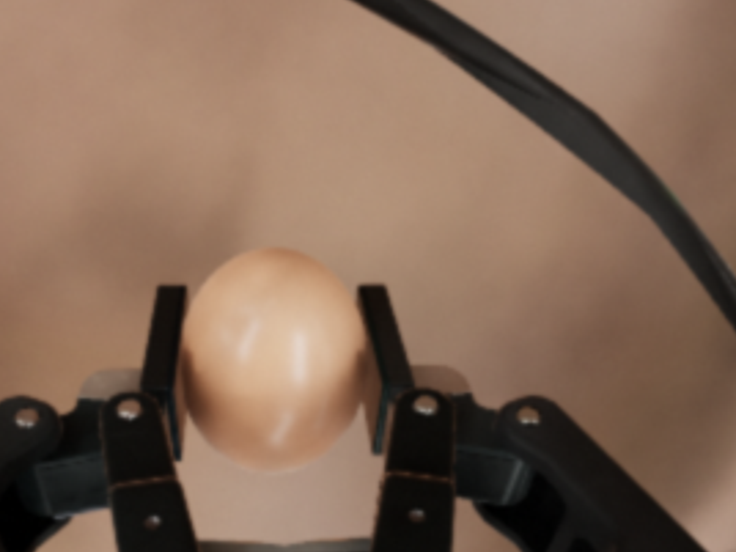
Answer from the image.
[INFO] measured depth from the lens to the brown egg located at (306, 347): 132 millimetres.
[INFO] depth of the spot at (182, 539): 91 millimetres.
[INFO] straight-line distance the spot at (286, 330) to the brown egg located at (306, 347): 5 millimetres.
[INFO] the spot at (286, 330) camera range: 131 millimetres.
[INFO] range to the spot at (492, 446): 125 millimetres.
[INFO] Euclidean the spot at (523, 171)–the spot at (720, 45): 88 millimetres.
